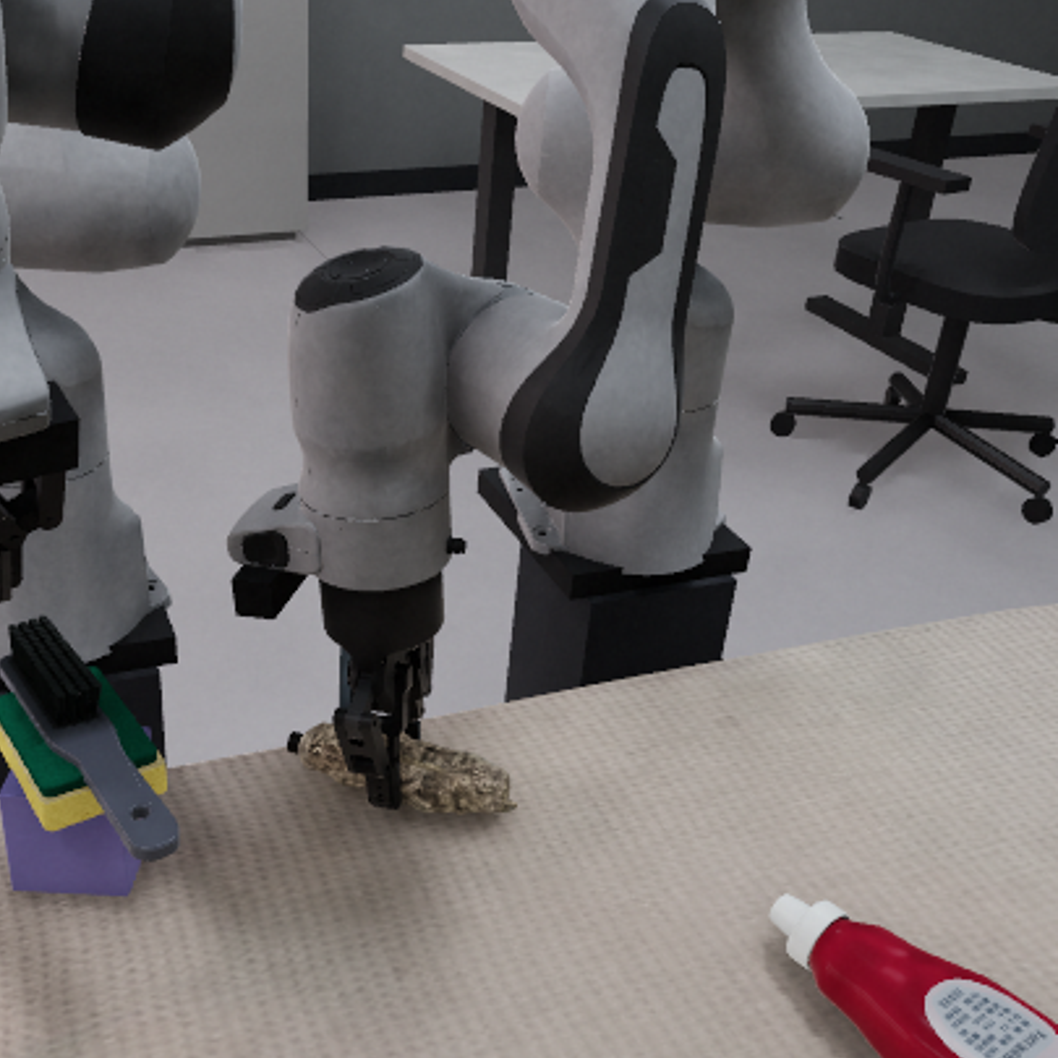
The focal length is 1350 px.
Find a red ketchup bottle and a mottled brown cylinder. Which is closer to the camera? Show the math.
Red ketchup bottle: at (913, 988), depth: about 71.3 cm
Mottled brown cylinder: at (442, 790), depth: about 85.9 cm
Compare the depths: 71.3 < 85.9
Closer: red ketchup bottle
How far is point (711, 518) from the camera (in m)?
1.157
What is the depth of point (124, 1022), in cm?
72.9
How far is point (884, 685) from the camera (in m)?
1.028
